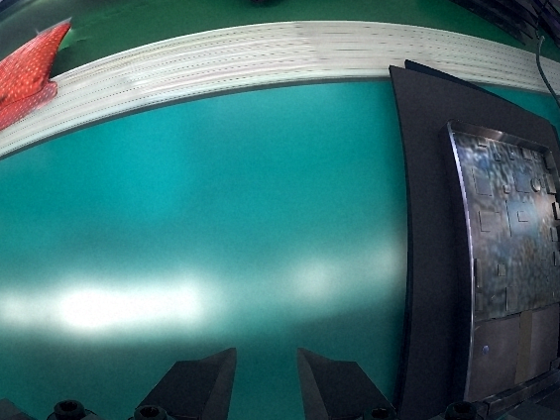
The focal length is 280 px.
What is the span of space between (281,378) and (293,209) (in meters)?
0.105

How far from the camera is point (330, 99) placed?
20.7cm

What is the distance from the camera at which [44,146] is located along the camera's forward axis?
185 mm

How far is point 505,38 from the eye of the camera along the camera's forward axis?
32.0 centimetres

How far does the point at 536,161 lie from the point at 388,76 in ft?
0.516

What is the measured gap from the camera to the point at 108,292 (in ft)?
0.508

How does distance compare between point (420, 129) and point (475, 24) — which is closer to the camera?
point (420, 129)

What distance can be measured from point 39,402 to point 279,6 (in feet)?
1.534

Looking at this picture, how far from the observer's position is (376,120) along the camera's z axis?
20.3 centimetres

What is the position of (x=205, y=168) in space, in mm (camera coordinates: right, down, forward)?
(-50, -28, 184)

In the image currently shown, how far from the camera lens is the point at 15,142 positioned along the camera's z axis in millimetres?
180

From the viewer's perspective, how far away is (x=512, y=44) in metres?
0.317

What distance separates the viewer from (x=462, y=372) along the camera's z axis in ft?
0.409

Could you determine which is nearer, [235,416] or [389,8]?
[235,416]

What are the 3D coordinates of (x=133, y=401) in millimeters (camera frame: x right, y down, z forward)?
(-92, 124, 134)

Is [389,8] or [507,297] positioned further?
[389,8]

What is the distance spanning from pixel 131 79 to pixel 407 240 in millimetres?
251

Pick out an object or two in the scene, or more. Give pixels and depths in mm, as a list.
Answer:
- red plastic bag (19,96): 190 mm
- rail (250,62): 209 mm
